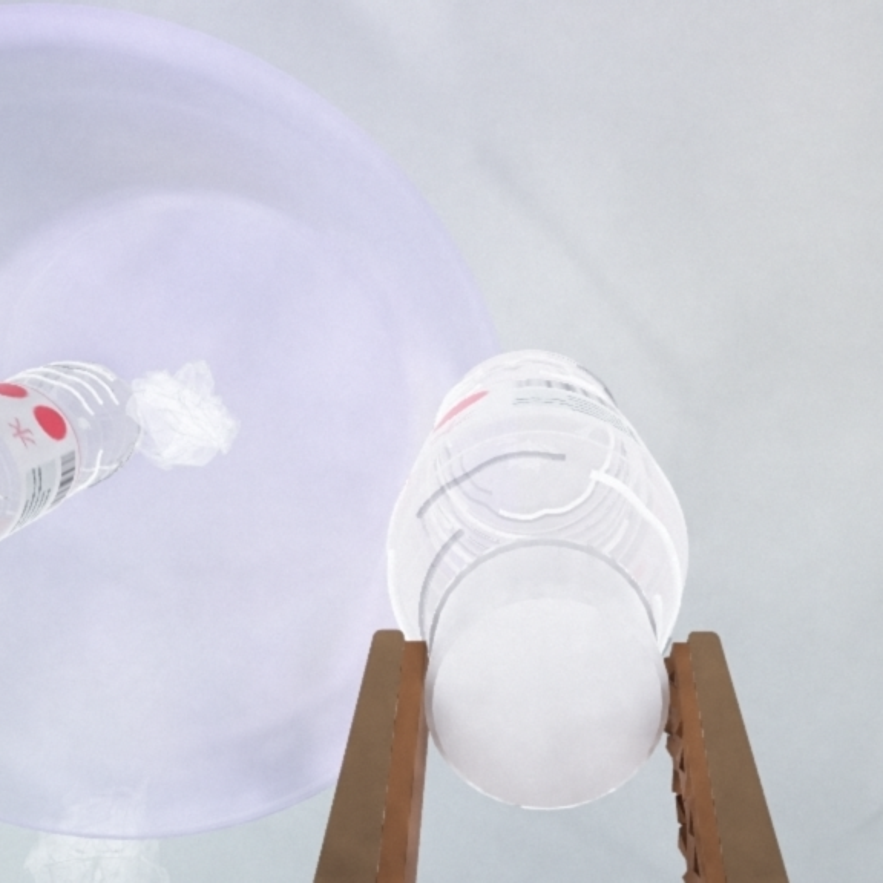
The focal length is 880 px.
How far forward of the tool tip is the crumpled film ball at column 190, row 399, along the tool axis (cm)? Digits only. 23.4
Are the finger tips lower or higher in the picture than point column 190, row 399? lower
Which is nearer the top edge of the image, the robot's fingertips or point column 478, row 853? the robot's fingertips
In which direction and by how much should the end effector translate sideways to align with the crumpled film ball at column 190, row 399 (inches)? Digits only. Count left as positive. +6.1
